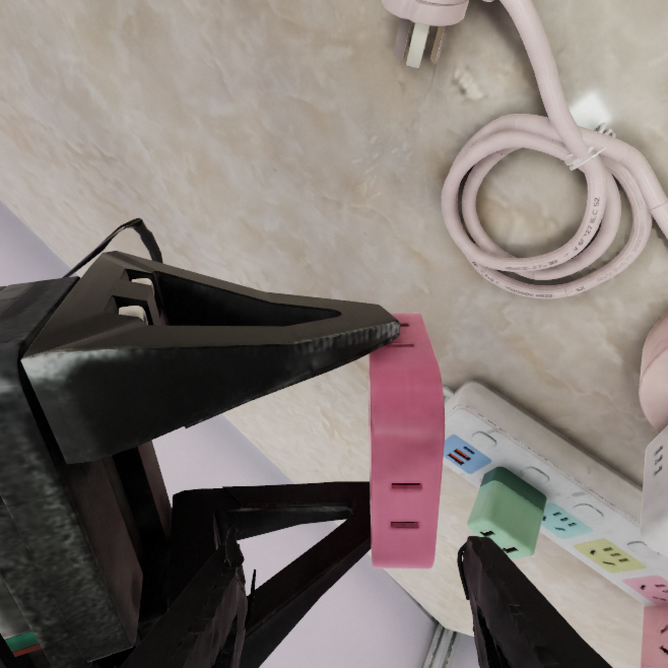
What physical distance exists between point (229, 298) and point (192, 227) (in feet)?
0.960

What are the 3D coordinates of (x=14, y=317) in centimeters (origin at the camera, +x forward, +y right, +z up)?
(7.6, -5.6, 0.3)

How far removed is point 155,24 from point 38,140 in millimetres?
239

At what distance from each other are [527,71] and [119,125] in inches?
12.16

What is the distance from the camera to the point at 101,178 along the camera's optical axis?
403mm

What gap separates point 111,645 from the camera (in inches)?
3.44

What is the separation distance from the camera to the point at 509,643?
0.222 ft

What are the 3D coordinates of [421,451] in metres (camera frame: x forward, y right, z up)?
(0.095, 0.020, -0.026)

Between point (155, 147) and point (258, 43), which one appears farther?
point (155, 147)

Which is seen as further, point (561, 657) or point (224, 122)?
point (224, 122)

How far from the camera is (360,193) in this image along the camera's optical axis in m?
0.262

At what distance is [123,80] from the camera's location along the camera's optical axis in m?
0.308

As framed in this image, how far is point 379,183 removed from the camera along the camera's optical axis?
250mm

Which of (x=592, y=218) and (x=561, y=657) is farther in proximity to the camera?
(x=592, y=218)

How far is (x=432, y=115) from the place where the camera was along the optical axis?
0.210 metres

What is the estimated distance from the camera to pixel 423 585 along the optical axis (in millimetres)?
634

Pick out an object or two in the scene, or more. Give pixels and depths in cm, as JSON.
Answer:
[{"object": "bright pink plug adapter", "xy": [400, 445], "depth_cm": 9.4}, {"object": "green plug adapter", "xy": [515, 520], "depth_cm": 28.3}]

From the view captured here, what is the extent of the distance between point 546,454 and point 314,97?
0.886ft
